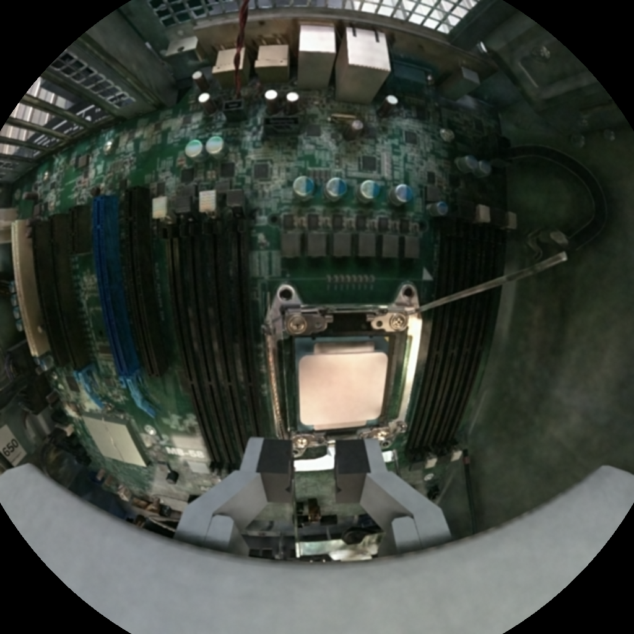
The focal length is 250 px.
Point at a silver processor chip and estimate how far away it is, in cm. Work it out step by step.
Position in the image: (340, 370)
Opposite edges: (295, 384), (384, 381)
Size in pixels = √((384 − 295)² + (384 − 381)²) = 89 px
True size ≈ 4.4 cm
Depth = focal length × true size ÷ size in pixels = 250 × 4.4 ÷ 89 = 12.4 cm
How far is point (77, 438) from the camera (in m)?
0.126
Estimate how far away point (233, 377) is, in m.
0.114
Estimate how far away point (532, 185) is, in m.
0.086
